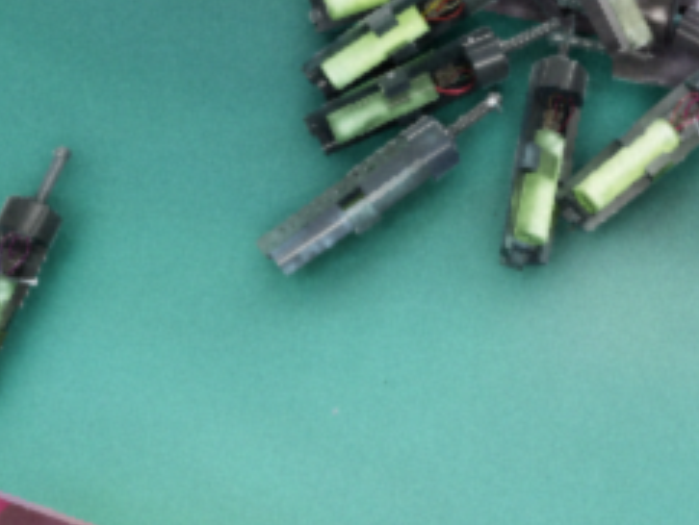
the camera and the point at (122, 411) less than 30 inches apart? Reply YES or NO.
YES
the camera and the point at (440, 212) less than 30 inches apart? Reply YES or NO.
YES
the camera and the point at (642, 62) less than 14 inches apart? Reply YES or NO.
NO
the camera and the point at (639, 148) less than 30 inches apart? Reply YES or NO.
YES
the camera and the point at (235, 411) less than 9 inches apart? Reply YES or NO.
NO
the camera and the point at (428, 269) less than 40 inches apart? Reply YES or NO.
YES
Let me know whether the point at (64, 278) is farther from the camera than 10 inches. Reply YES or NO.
YES
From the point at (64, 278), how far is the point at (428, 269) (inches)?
6.6
